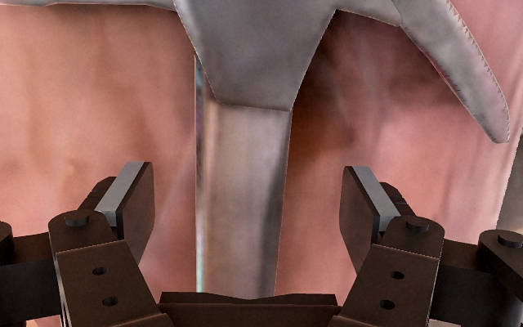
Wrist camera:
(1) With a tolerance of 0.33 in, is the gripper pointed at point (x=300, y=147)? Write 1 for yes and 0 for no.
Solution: 0
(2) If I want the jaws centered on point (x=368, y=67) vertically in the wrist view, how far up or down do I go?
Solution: 1.5 in up in the wrist view.
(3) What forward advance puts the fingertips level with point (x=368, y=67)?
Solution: It's 0.5 in.
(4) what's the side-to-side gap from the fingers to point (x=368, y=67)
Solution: 1.5 in to the right.
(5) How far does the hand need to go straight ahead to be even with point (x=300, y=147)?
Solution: Still 0.7 in.
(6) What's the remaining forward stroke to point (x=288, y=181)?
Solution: Looks like 0.9 in.
